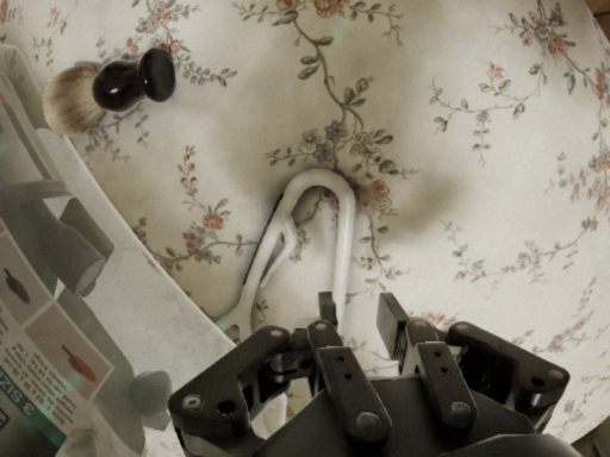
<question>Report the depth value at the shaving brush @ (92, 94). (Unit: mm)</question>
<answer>154</answer>
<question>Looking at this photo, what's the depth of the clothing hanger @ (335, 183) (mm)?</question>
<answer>182</answer>
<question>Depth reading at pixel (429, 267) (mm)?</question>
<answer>197</answer>
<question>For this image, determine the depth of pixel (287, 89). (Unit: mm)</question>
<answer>159</answer>
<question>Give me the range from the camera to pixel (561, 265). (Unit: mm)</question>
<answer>178</answer>
